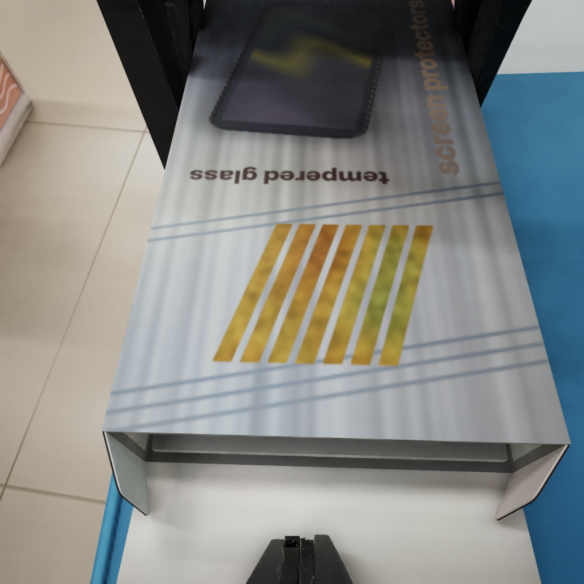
Question: For this image, is the camera closer to the point at (411, 551) or not, when compared with the point at (380, 154)?
Answer: yes

Question: For this image, is the camera closer to the point at (406, 235) or not, when compared with the point at (299, 422)?
Answer: no

Question: For this image, is the camera closer to the point at (477, 224) or not, when compared with the point at (280, 398)?
Answer: no

Question: how far apart the point at (411, 551) and the point at (385, 311)
In centimeters, please.
Answer: roughly 4.7 centimetres

Question: Distance of the point at (385, 311) from the lens? In centimeters, please.
Answer: roughly 9.5 centimetres

